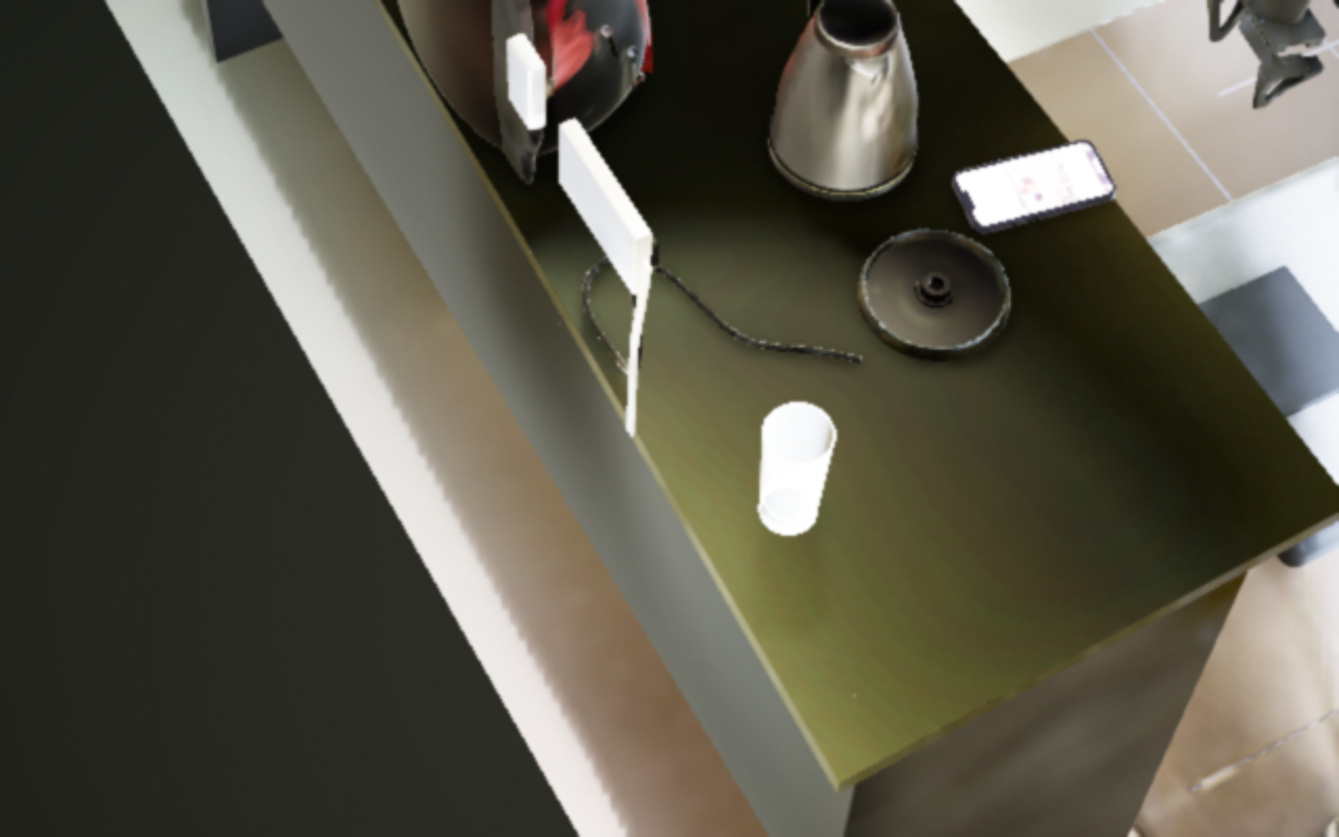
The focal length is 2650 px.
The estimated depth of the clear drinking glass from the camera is 2.4 meters.
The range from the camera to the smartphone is 2.7 meters.
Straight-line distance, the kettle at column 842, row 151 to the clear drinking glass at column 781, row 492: 0.4 meters.
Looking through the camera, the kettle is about 2.7 meters away.
